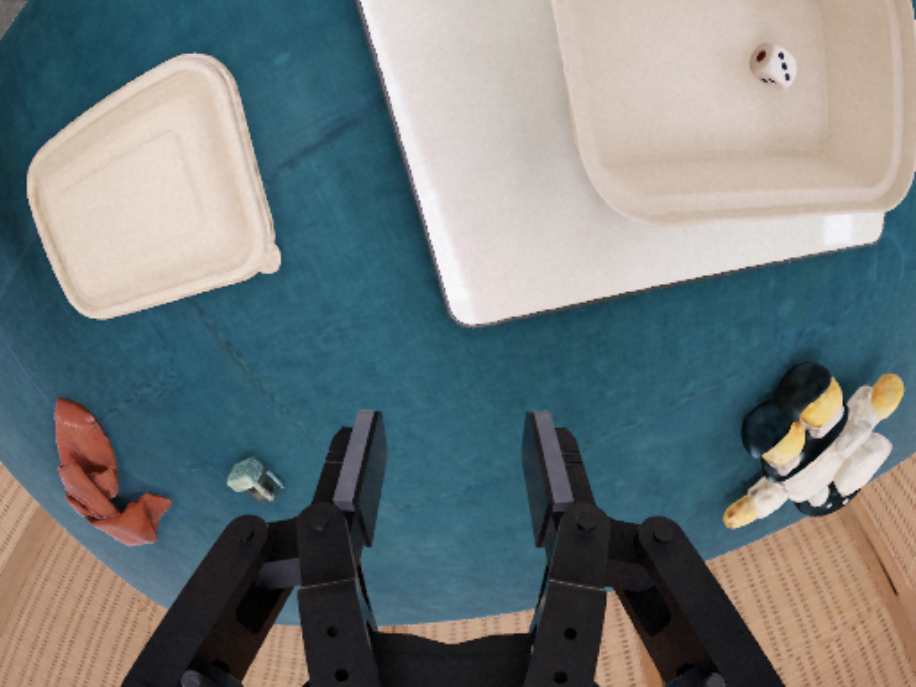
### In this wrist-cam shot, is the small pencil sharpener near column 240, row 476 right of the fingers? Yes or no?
No.

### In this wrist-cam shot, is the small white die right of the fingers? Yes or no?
Yes.

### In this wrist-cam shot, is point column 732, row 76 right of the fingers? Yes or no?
Yes.

